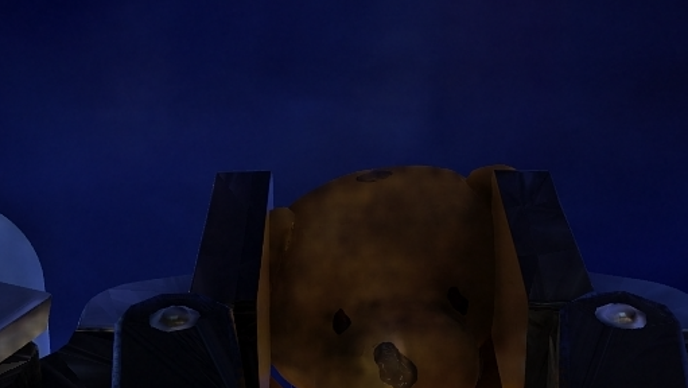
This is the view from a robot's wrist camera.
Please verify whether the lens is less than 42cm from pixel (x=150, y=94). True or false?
True.
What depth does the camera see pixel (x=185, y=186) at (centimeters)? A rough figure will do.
Relative to the camera, pixel (x=185, y=186) sits at a depth of 22cm.
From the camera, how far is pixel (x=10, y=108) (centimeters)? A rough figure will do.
Relative to the camera, pixel (x=10, y=108) sits at a depth of 21cm.
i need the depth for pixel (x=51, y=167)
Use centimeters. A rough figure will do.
In camera coordinates, pixel (x=51, y=167) has a depth of 21cm.
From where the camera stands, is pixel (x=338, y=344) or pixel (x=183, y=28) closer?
Pixel (x=338, y=344) and pixel (x=183, y=28) differ in depth, and the closer of them is pixel (x=338, y=344).
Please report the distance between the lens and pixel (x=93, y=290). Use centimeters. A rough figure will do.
The distance between the lens and pixel (x=93, y=290) is 22cm.
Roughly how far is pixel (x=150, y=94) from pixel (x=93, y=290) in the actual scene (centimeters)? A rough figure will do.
From pixel (x=150, y=94) to pixel (x=93, y=290) it is 4cm.
